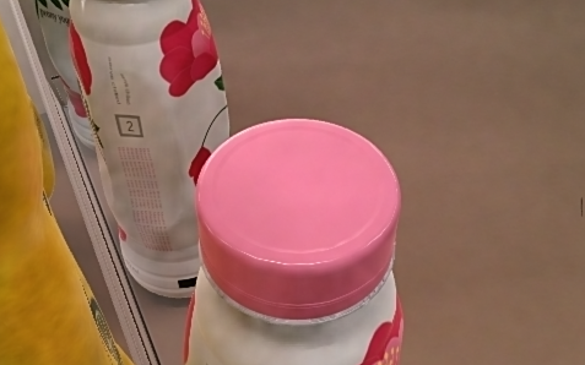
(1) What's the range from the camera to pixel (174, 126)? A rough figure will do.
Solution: 9 inches
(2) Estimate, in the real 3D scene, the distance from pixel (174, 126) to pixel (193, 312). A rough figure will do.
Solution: 4 inches
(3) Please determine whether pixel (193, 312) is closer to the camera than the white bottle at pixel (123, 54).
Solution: Yes
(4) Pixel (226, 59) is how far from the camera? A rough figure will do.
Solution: 19 inches
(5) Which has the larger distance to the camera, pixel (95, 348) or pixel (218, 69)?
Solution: Pixel (218, 69)
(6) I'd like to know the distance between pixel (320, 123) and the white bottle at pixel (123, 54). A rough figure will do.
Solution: 5 inches
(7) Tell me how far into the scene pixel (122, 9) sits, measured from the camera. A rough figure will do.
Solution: 8 inches
